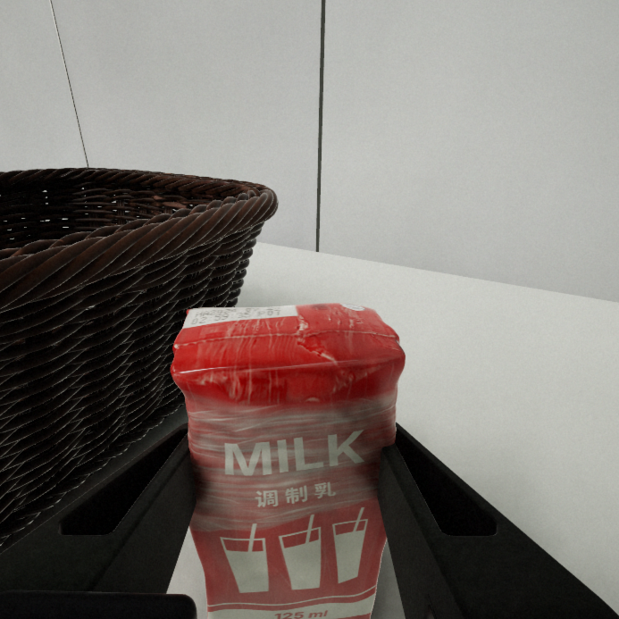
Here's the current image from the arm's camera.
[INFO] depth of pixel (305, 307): 9.0 centimetres
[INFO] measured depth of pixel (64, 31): 53.1 centimetres
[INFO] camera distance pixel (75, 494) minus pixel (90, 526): 9.0 centimetres
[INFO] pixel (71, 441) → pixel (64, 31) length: 62.2 centimetres
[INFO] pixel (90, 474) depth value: 15.8 centimetres
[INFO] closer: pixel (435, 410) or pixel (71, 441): pixel (71, 441)
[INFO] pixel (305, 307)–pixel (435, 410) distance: 14.2 centimetres
